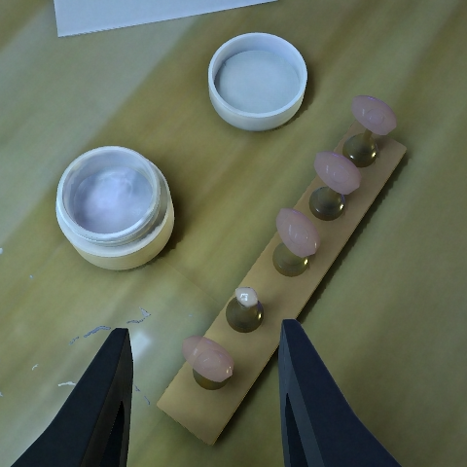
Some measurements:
For alignment with the white jar near (119, 197), would you move the gripper left or right?
left
how much to nudge the hand left or right for the white jar lid near (253, 95)
1.5 cm to the right
How far are you from the surface at (85, 339)? Measure from the fingertips.
6.5 cm
Should you shift left or right to be lined up with the surface at (20, 137)?
left
How deep is the white jar near (119, 197) relative to the fingertips, in the gripper's pointing direction?
6.4 cm
